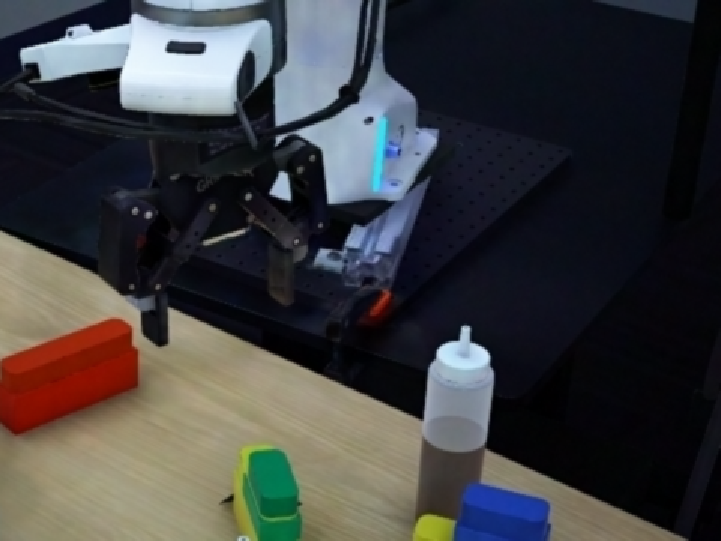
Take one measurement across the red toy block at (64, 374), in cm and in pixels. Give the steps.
Physical span ≈ 6.5 cm
Edge pixels: (51, 340), (78, 410)
Span in the image = √((78 - 51)² + (410 - 340)²) = 75 px
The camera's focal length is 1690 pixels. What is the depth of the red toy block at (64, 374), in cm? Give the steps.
Depth = focal length × physical span / span in the image = 1690 × 6.5 / 75 = 146.5 cm
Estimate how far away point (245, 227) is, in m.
1.024
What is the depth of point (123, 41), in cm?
100.4
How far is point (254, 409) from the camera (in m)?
1.442
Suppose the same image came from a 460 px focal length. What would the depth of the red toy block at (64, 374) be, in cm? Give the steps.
Depth = focal length × physical span / span in the image = 460 × 6.5 / 75 = 39.9 cm
